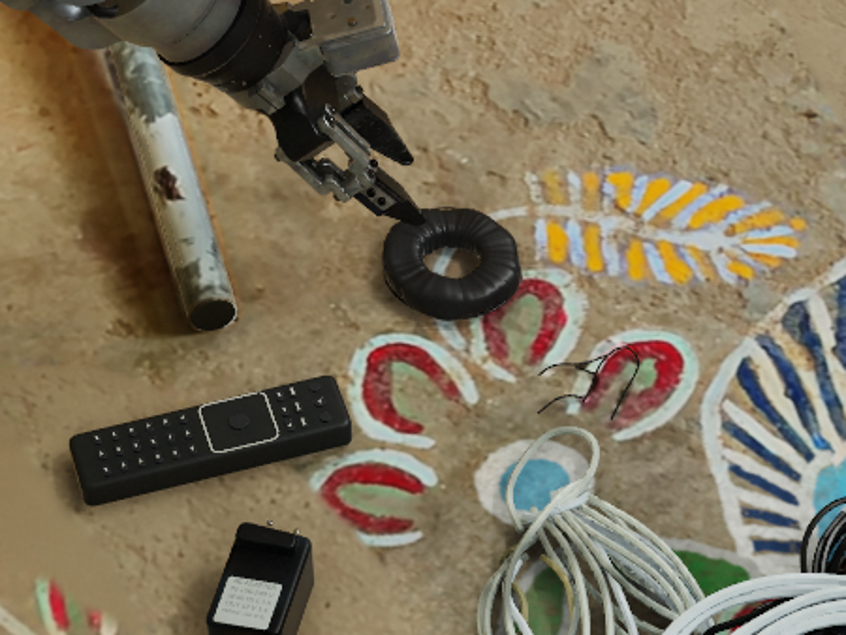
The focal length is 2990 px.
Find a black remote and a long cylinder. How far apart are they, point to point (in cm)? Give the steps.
Black remote: pixel (243, 444), depth ≈ 170.2 cm
Long cylinder: pixel (166, 151), depth ≈ 184.5 cm
Difference in the image plane ≈ 18.3 cm
Depth difference = 184.5 - 170.2 = 14.3 cm
Straight-line distance = sqrt(difference in the image plane^2 + depth difference^2) = sqrt(18.3^2 + 14.3^2) = 23.2 cm
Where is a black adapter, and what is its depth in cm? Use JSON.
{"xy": [277, 602], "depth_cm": 160.1}
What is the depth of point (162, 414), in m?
1.72
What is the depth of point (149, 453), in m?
1.70
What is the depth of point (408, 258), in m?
1.80
